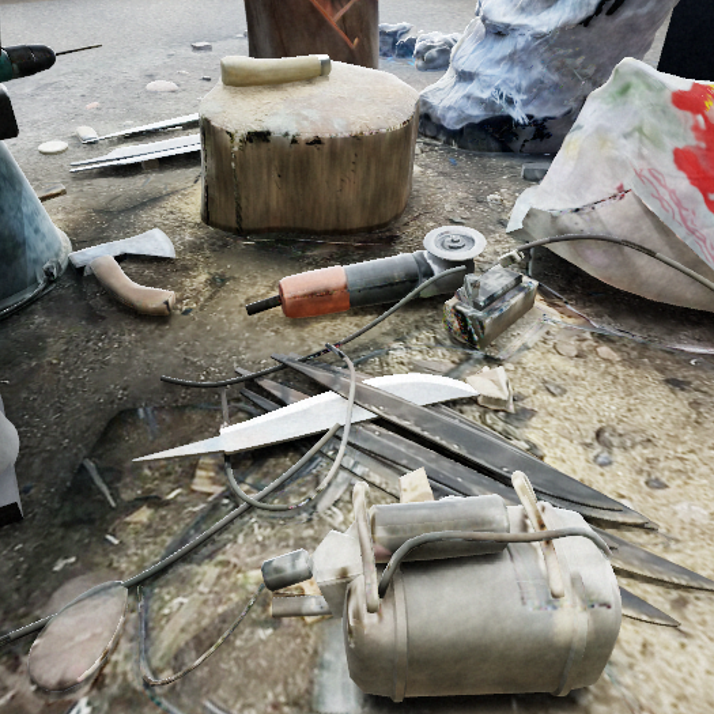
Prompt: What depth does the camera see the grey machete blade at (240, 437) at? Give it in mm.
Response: 681 millimeters

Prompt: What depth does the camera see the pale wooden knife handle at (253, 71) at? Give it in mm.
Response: 975 millimeters

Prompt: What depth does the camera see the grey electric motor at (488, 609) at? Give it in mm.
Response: 455 millimeters

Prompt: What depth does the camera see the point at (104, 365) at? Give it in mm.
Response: 787 millimeters

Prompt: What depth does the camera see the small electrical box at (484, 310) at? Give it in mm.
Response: 825 millimeters

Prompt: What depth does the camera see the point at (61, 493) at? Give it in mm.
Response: 652 millimeters

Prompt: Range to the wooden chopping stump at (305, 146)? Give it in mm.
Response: 931 millimeters

